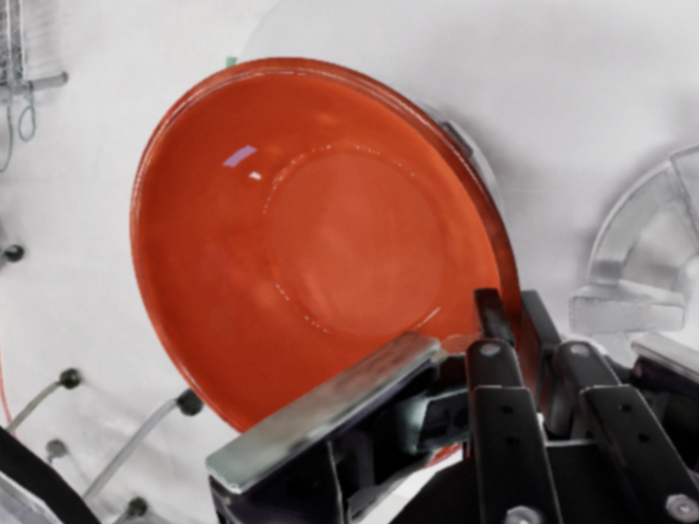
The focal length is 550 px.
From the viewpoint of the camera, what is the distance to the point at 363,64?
0.240 m

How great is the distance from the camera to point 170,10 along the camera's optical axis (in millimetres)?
803

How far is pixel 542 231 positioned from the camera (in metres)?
0.230

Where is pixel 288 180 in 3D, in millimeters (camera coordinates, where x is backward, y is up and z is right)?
(-234, 35, -26)

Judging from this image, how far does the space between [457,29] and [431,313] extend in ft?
0.393

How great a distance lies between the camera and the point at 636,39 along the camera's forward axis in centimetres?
18.4

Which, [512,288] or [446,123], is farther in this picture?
[446,123]

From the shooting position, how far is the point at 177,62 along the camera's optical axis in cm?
83.2

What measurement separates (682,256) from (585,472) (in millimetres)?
149

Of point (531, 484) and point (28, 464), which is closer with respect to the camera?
point (28, 464)

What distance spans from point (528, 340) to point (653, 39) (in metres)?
0.133

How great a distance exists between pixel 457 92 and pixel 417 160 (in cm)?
5.2

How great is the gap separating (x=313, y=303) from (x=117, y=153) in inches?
33.98

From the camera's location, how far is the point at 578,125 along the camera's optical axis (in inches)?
8.15

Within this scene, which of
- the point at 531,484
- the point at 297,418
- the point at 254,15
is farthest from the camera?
the point at 254,15

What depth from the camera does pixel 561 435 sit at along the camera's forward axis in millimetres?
125

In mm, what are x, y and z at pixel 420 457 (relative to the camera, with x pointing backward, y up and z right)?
(-122, -45, 16)

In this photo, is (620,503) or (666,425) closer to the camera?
(620,503)

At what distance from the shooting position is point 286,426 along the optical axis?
3.69 inches

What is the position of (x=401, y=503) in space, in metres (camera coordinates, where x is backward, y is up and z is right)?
(-0.954, -0.446, 0.091)

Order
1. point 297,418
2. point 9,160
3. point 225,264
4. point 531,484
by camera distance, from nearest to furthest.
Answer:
point 531,484 < point 297,418 < point 225,264 < point 9,160

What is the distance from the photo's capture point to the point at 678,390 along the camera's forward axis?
104mm

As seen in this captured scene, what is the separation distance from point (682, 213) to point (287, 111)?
16.0 centimetres
